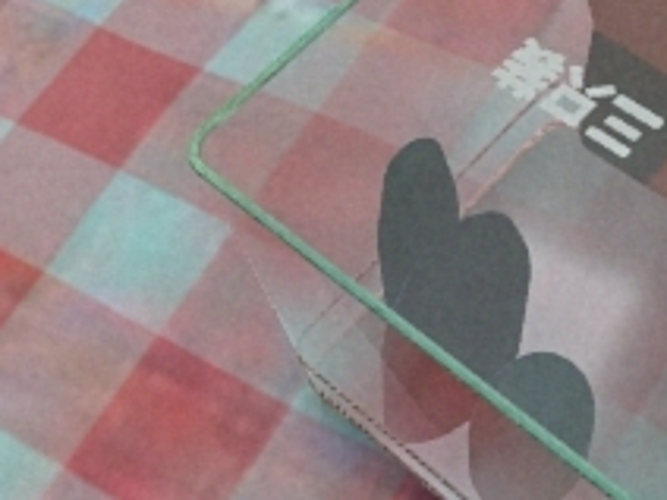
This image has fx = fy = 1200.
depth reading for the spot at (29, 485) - 232 millimeters
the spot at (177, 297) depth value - 249 millimeters
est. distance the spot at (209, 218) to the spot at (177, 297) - 20 millimeters
